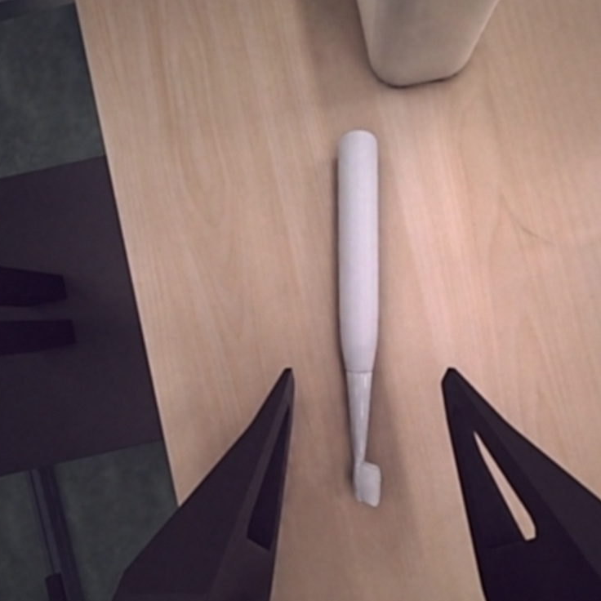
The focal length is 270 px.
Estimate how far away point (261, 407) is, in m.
0.096
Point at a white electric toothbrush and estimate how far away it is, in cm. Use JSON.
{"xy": [358, 358], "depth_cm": 16.0}
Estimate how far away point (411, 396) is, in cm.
18.1
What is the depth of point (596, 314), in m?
0.183
